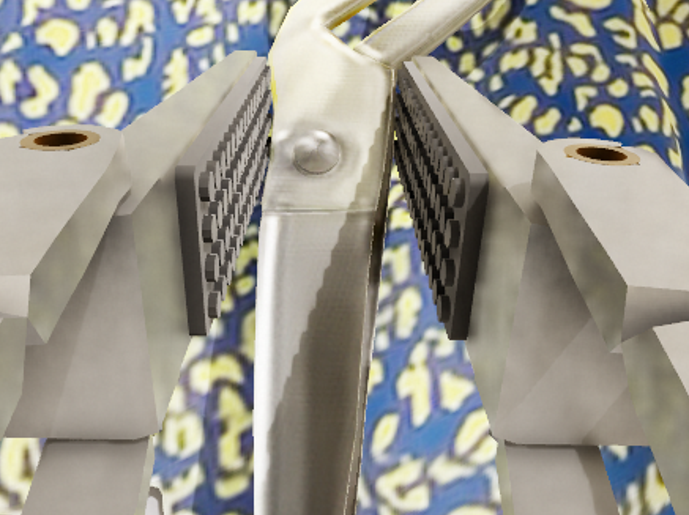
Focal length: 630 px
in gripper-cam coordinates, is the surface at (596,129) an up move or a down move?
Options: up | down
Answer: down
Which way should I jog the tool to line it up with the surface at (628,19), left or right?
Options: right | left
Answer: right
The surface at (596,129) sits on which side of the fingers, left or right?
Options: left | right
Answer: right
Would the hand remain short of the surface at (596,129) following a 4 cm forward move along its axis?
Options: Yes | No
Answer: No
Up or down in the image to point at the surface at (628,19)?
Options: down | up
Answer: up
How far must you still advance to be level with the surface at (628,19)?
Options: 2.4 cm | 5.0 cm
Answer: 5.0 cm
